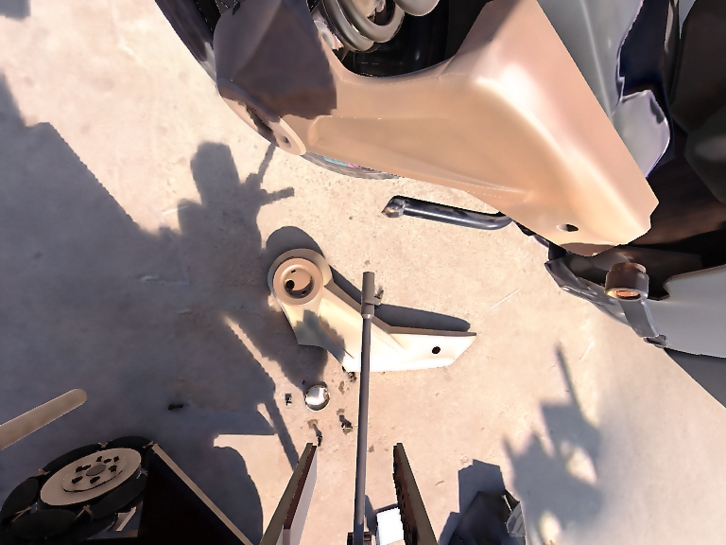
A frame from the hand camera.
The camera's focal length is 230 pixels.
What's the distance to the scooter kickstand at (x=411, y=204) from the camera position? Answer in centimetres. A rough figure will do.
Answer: Maybe 29 cm.
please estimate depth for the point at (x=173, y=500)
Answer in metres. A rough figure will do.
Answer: Estimated at 0.30 m.
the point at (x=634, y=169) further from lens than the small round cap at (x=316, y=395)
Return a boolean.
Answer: False
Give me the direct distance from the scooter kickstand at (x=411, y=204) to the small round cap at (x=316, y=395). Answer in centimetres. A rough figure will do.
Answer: 39 cm
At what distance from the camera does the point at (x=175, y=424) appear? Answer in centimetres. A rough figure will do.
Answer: Roughly 41 cm from the viewpoint.
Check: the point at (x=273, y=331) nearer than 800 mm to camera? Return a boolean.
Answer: True
